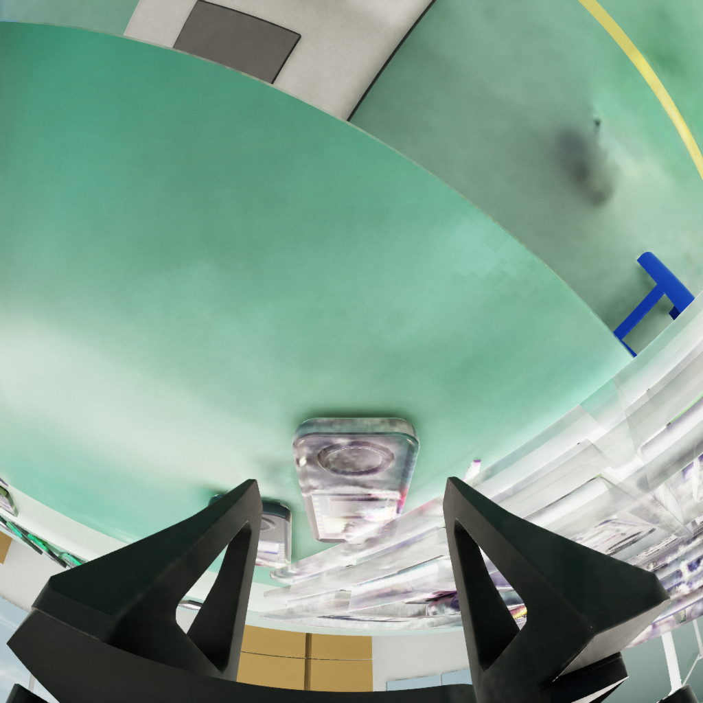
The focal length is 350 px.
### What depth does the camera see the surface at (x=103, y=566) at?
4.4 cm.

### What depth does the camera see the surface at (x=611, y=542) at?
13.1 cm.

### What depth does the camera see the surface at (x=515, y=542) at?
5.8 cm.

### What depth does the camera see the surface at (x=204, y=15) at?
33.6 cm.

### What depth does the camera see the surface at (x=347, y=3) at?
34.6 cm.

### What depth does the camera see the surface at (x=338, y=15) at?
36.1 cm.

